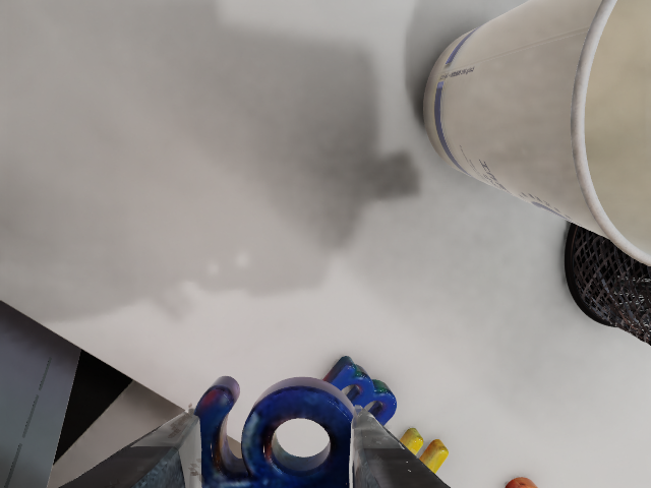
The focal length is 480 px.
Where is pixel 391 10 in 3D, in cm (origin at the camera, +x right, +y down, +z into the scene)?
(2.2, -7.7, 15.9)

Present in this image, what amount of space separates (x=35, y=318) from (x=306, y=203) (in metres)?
0.096

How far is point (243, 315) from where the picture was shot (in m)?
0.174

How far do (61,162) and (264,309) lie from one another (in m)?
0.081

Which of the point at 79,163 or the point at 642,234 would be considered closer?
the point at 642,234

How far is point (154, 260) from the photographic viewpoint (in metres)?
0.161

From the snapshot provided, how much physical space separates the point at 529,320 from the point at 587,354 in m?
0.040

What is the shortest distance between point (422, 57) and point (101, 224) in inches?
4.73

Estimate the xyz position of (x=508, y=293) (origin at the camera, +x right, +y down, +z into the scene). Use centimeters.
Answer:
(7.6, 2.1, 20.2)

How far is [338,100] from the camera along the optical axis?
162 millimetres

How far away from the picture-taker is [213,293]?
0.169 m

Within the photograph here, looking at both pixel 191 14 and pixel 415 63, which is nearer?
pixel 191 14

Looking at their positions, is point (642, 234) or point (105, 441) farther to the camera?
point (105, 441)

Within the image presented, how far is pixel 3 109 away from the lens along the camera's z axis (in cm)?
13.8

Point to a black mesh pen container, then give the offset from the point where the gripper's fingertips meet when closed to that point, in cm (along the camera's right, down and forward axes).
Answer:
(584, 257), offset (11.8, -3.2, 10.7)

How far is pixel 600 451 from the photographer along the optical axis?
24.3 centimetres

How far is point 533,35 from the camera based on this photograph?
108 millimetres

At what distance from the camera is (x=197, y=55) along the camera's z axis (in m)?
0.148
